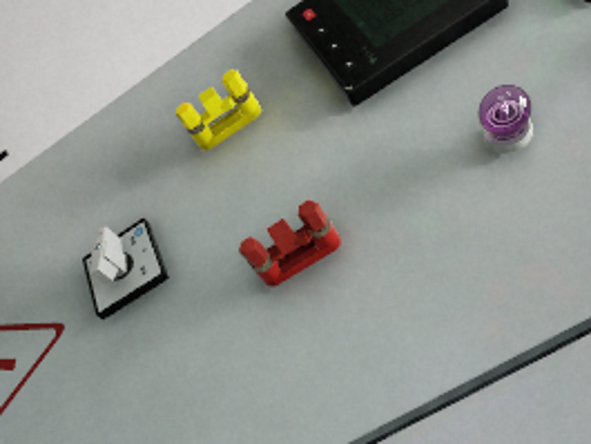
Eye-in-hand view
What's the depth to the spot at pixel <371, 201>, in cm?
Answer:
34.0cm.
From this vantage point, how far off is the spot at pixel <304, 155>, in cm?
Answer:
37.6cm.
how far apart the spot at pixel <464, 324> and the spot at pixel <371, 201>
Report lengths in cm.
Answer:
8.6cm.
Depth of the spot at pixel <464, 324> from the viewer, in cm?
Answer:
28.5cm.
